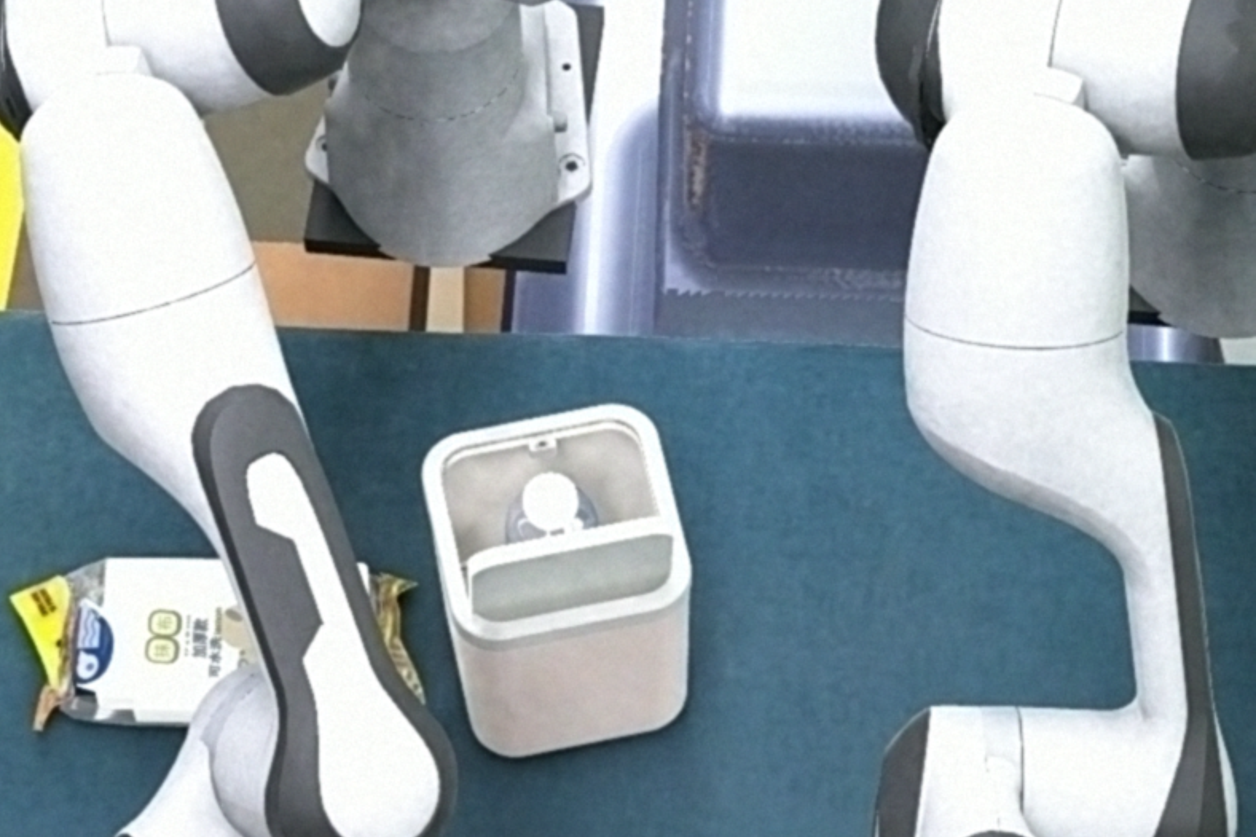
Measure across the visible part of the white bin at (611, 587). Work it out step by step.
Real size ≈ 20.4 cm
Edges: (534, 417), (598, 741)
Size in the image = sqrt((598 - 534)^2 + (741 - 417)^2) = 330 px
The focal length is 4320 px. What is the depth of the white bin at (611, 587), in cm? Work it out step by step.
Distance from the camera = focal length * real size / size in the image = 4320 * 20.4 / 330 = 267.1 cm
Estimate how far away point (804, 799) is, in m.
2.58
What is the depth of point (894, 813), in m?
2.21
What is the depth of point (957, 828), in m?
2.16
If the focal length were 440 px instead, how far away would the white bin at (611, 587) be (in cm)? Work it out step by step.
Distance from the camera = focal length * real size / size in the image = 440 * 20.4 / 330 = 27.2 cm
